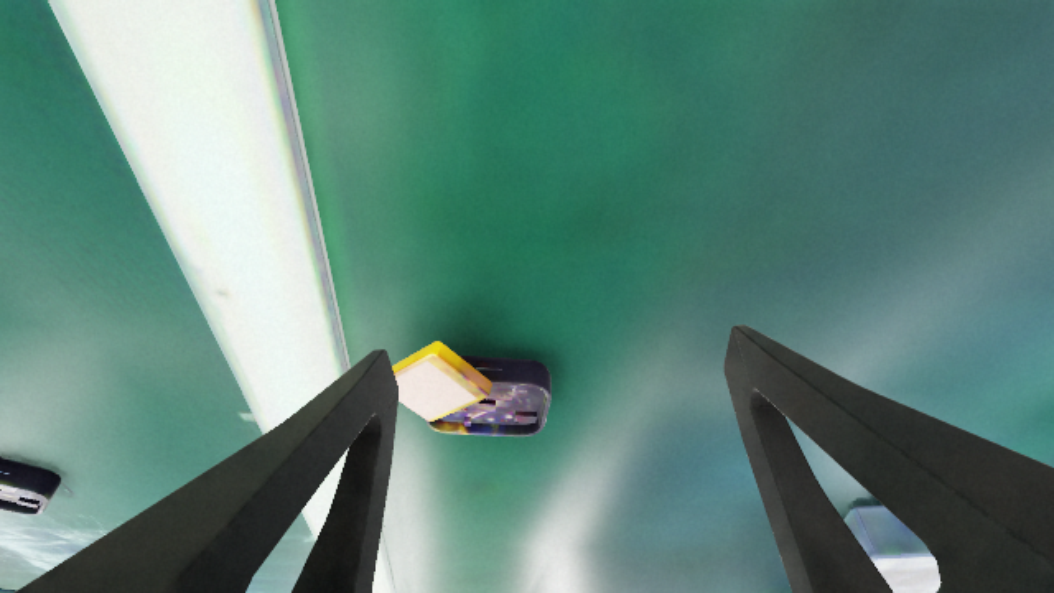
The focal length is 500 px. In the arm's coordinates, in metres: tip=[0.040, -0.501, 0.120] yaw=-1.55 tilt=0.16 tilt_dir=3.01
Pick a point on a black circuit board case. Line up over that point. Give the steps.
Black circuit board case: at (429, 389)
Where the gripper would land: (550, 225)
Offset right in the picture ≈ -0.045 m
Offset up in the picture ≈ -0.049 m
Picture right, in the arm's axes = (cos(yaw), sin(yaw)) = (cos(-1.55), sin(-1.55)) = (0.021, -1.000)
Picture up, in the arm's axes = (-sin(yaw), cos(yaw)) = (1.000, 0.021)
Move = offset right × picture right + offset up × picture up = -0.045 × (0.021, -1.000) + (-0.049) × (1.000, 0.021) = (-0.050, 0.044) m
Target = tip + move = (0.040, -0.501) + (-0.050, 0.044) = (-0.010, -0.457) m
Length of the move = √((-0.050)² + 0.044²) = 0.067 m
Lined up before moving (within 0.02 m)? 0.067 ≥ 0.02, so no
